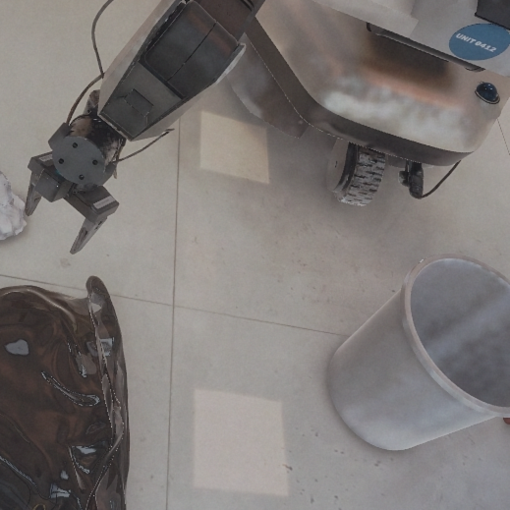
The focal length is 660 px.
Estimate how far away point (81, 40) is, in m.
1.245
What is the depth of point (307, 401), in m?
0.991
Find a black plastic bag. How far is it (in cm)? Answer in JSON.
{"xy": [52, 402], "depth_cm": 81.3}
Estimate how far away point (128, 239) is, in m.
1.039
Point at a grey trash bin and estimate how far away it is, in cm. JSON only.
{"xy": [438, 319], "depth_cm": 101.9}
